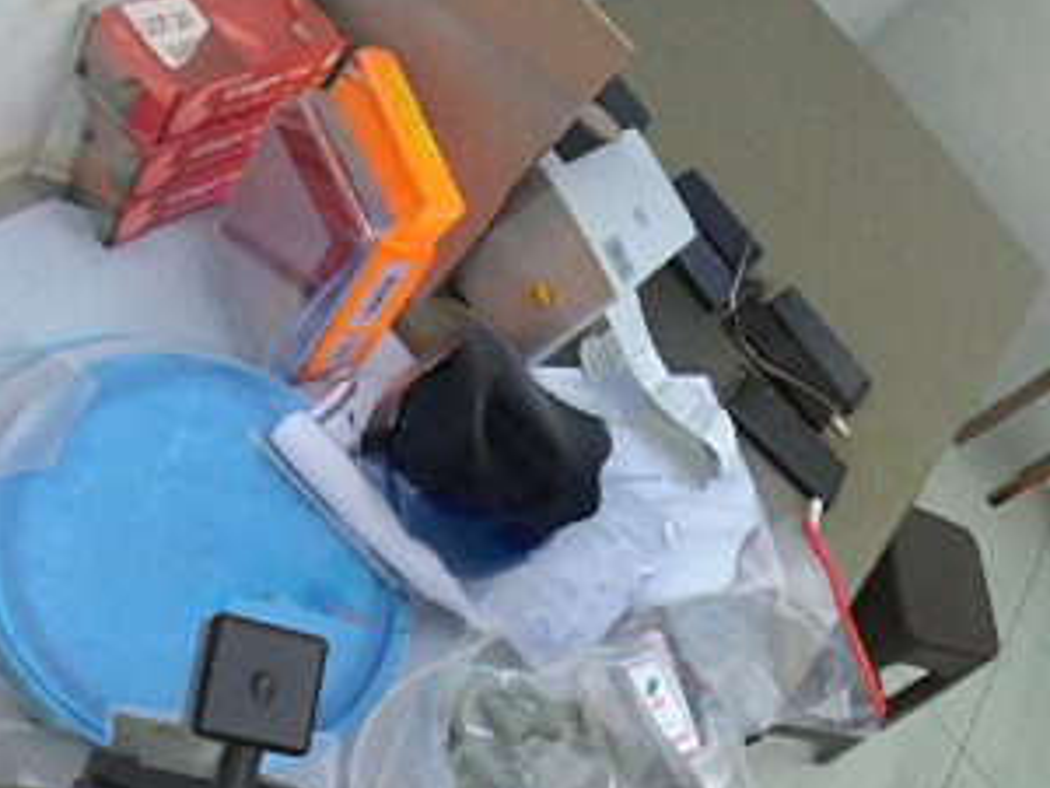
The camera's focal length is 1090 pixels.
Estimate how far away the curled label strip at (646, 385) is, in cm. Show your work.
Actual size: about 18.2 cm
Opposite edges: (601, 325), (713, 475)
Apparent size = sqrt((713 - 601)^2 + (475 - 325)^2) = 187 px
Depth = focal length * actual size / apparent size = 1090 * 18.2 / 187 = 106.1 cm
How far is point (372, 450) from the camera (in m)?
0.827
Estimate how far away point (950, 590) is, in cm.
185.5
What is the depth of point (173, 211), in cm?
84.4
